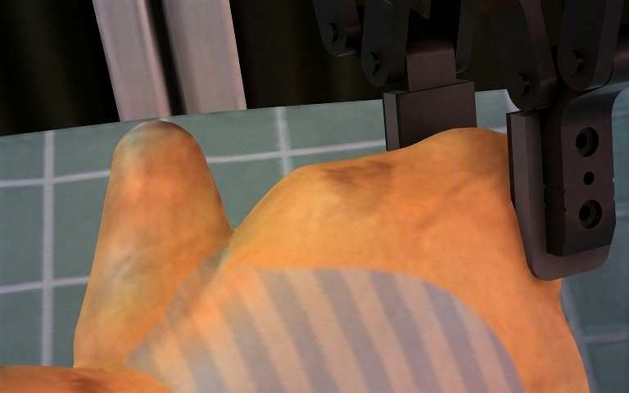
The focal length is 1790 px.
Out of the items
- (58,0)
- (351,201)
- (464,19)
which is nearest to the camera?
(351,201)

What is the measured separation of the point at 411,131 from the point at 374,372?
0.086 metres

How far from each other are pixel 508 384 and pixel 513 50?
0.232 ft

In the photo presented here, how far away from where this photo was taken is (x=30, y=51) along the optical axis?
0.828 meters

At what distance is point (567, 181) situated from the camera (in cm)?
38.2

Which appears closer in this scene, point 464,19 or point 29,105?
point 464,19

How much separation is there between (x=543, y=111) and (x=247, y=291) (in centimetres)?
7.4

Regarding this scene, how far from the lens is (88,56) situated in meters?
0.831

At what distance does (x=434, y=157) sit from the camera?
0.399 metres

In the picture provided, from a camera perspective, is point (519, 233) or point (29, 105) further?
point (29, 105)

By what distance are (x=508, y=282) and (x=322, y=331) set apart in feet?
0.153

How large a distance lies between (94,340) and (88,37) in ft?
1.500

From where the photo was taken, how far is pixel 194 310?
37.8 centimetres

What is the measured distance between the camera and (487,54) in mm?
878

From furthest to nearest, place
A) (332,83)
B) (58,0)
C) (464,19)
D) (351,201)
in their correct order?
(332,83)
(58,0)
(464,19)
(351,201)

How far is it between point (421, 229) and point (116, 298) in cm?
6.7

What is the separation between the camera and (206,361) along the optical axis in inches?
14.37

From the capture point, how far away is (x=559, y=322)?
0.395 metres

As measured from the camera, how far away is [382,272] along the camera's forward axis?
371mm

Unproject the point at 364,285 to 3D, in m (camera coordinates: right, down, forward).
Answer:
(0.010, 0.018, 0.369)

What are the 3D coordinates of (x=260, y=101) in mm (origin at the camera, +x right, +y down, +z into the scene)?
(-26, -46, 861)

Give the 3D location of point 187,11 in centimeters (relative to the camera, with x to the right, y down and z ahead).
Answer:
(-5.8, -8.4, 80.8)

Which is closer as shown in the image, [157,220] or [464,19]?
[157,220]
